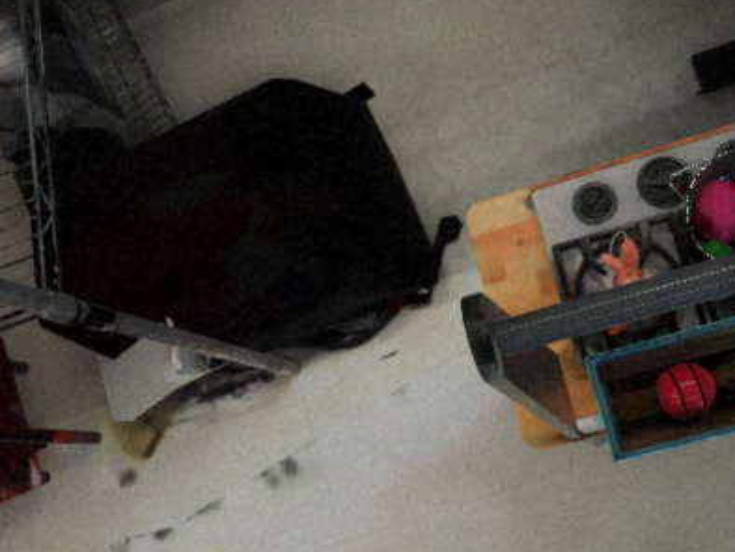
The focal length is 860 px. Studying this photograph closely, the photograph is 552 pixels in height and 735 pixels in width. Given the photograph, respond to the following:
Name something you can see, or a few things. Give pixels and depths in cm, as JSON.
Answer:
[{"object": "red toy", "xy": [694, 394], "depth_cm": 75.0}, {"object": "pink plush rabbit", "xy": [625, 273], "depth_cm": 88.9}]

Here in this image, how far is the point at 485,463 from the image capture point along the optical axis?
151.8 centimetres

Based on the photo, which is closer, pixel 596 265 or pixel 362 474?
pixel 596 265

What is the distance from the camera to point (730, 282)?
43.7cm

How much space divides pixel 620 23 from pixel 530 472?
2.796 ft

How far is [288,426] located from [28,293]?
30.61 inches

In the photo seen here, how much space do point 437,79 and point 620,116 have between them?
36.4cm

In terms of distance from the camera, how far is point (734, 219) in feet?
2.82

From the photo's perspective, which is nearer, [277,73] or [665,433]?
[665,433]

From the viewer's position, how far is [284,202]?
4.340ft

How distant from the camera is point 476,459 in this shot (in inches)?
60.02

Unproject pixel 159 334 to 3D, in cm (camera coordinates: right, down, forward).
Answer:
(-27.9, 8.0, 118.9)

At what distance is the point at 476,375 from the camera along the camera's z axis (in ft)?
5.11

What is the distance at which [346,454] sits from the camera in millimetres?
1600

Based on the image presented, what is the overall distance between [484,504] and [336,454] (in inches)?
11.44

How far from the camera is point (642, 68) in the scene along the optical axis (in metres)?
1.58

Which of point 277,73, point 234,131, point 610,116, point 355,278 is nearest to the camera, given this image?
point 234,131

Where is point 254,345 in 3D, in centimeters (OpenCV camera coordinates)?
(-20.4, 12.8, 159.3)
